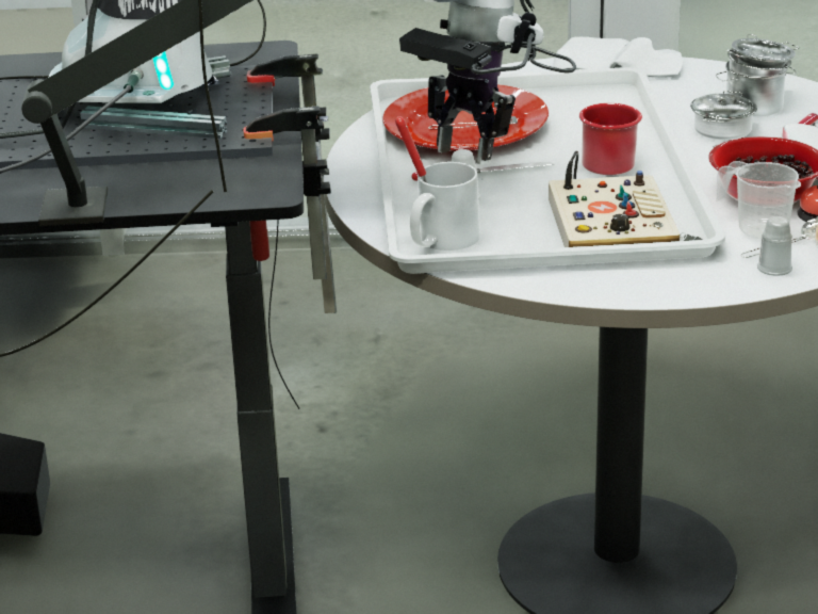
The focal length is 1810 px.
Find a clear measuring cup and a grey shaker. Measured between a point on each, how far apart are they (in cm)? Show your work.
Clear measuring cup: pixel (774, 180), depth ≈ 246.9 cm
Grey shaker: pixel (771, 248), depth ≈ 234.2 cm
Difference in the image plane ≈ 10.2 cm
Depth difference = 246.9 - 234.2 = 12.7 cm
Straight-line distance = sqrt(difference in the image plane^2 + depth difference^2) = sqrt(10.2^2 + 12.7^2) = 16.3 cm
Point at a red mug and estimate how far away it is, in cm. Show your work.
Pixel: (600, 144)
Opposite edges: (581, 138), (636, 138)
Size in pixels = 636 - 581 = 55 px
Physical size ≈ 8.0 cm
Distance = focal length * physical size / size in pixels = 1810 * 8.0 / 55 = 263.3 cm
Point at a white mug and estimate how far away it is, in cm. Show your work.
Pixel: (445, 222)
Opposite edges: (445, 162), (445, 250)
Size in pixels = 250 - 162 = 88 px
Physical size ≈ 12.4 cm
Distance = focal length * physical size / size in pixels = 1810 * 12.4 / 88 = 255.0 cm
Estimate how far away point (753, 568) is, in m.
3.013
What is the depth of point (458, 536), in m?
3.117
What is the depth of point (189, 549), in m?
3.108
